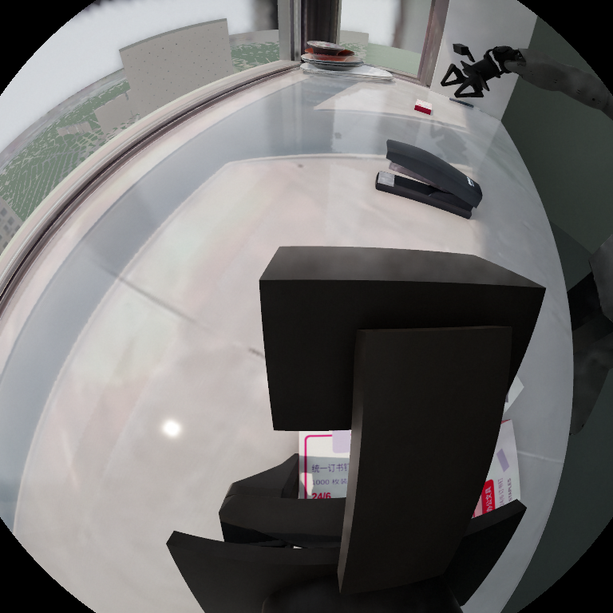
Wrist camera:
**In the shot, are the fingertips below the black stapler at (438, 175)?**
yes

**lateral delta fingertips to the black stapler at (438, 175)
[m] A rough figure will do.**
0.12 m right

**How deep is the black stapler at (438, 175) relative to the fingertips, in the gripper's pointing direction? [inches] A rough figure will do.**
approx. 3 in

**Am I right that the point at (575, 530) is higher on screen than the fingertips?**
no

